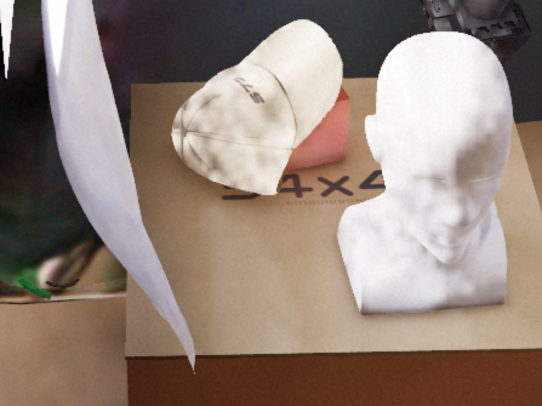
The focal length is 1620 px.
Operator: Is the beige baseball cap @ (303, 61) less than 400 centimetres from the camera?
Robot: yes
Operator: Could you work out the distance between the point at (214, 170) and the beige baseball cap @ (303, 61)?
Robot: Close to 18 centimetres.
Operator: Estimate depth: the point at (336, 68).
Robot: It's roughly 204 centimetres from the lens.
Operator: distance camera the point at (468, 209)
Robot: It's roughly 176 centimetres from the lens.
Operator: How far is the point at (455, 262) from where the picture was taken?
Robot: 188 centimetres.
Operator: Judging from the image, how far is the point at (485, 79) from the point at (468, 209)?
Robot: That's roughly 14 centimetres.
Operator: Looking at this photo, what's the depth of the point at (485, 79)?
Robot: Estimated at 174 centimetres.
